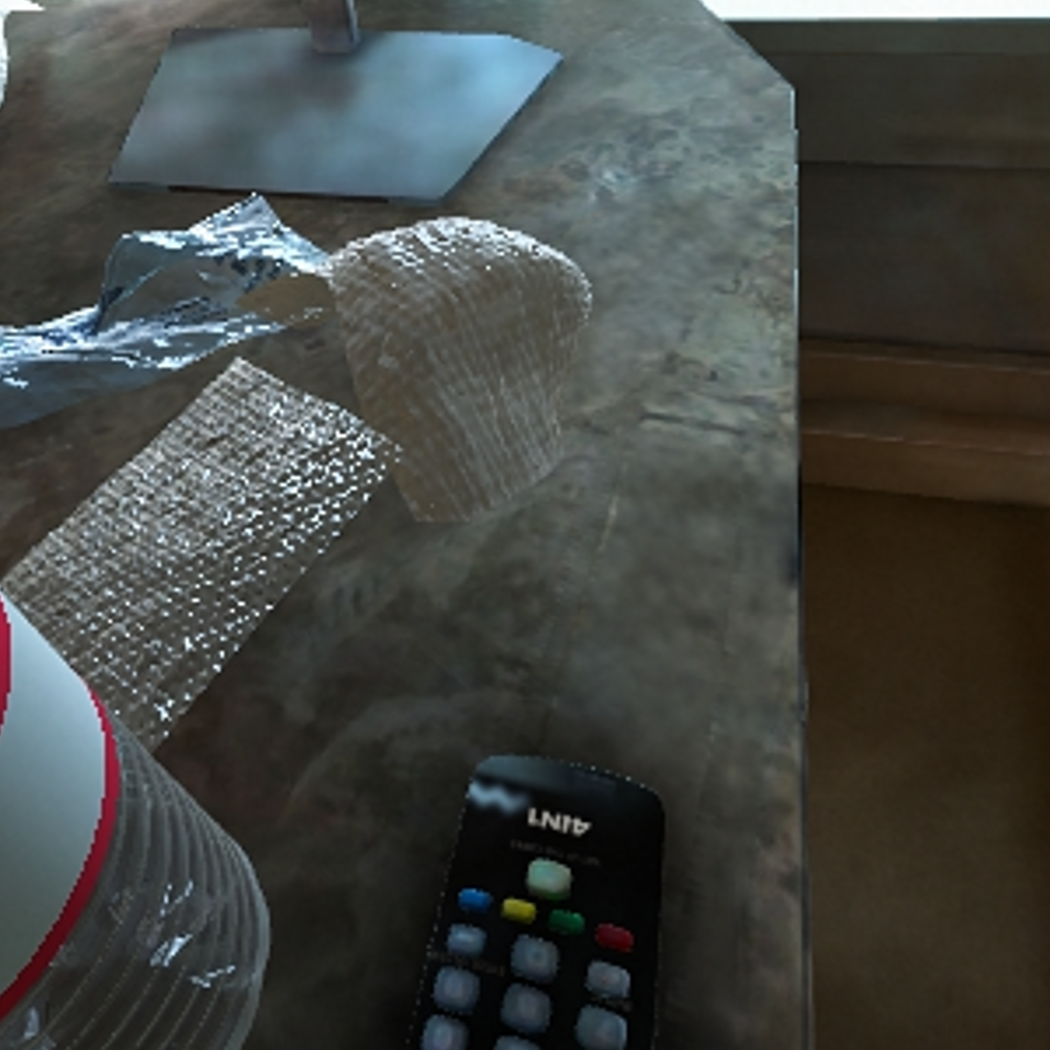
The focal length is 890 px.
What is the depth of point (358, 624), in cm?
25.8
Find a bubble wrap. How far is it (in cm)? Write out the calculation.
Position in the image: (460, 362)
Endpoints: (367, 238), (556, 464)
Size in the image = √((556 - 367)² + (464 - 238)²) = 295 px
True size ≈ 9.2 cm
Depth = focal length · true size / size in the image = 890 · 9.2 / 295 = 27.8 cm
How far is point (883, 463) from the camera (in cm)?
89.0
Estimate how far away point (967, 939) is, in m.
0.654
